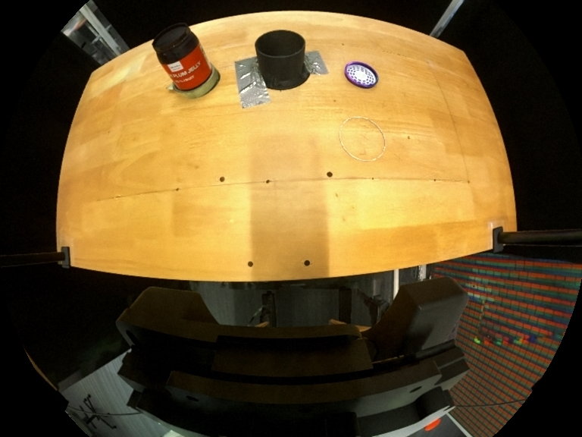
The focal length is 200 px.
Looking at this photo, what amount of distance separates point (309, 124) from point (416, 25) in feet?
2.649

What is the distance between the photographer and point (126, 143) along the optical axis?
0.961ft

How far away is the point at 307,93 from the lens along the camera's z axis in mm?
301

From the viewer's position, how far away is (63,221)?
28.2 centimetres

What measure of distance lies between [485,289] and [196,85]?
3.837 ft

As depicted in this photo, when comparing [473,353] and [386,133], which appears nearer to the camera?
[386,133]

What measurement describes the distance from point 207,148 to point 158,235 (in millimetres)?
162

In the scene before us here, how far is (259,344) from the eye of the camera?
0.034 meters

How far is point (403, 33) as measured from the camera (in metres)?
0.319

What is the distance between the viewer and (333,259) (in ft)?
0.939

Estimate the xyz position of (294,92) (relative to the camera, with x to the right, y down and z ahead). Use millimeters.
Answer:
(6, -213, 300)

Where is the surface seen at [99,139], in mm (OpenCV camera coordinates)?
(-433, -179, 293)

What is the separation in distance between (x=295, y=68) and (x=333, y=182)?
0.197 meters

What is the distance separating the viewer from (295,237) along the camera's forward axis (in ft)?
0.943

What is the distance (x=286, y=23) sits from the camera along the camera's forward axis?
0.313 m

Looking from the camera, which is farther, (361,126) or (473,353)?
(473,353)

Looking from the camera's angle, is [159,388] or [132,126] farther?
[132,126]
